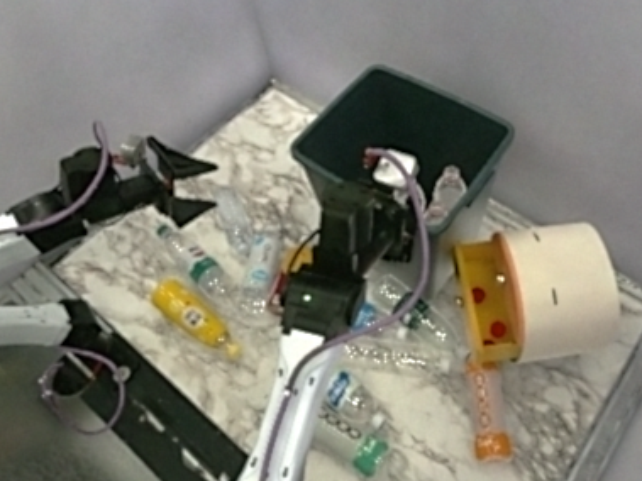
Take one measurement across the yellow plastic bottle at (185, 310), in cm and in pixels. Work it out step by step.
Real size ≈ 19.9 cm
Endpoints: (157, 286), (230, 347)
Size in the image = √((230 − 157)² + (347 − 286)²) = 95 px
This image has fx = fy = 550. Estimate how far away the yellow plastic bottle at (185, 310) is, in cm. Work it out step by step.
Depth = focal length × real size / size in the image = 550 × 19.9 / 95 = 115.2 cm
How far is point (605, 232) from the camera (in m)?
1.127
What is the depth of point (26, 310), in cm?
94.4
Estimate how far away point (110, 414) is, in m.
1.053
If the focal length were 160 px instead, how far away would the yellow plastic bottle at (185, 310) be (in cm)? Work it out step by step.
Depth = focal length × real size / size in the image = 160 × 19.9 / 95 = 33.5 cm
